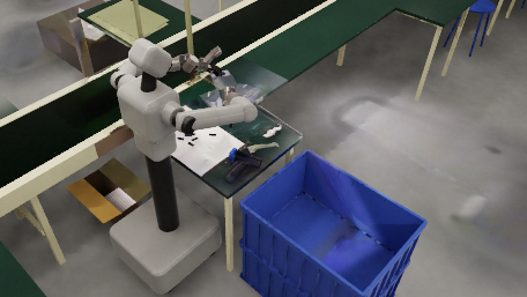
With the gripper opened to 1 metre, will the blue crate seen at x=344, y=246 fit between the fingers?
yes
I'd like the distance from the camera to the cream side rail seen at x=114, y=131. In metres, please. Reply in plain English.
Roughly 2.67 metres.
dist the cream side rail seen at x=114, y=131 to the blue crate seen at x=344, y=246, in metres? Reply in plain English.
approx 1.43 metres
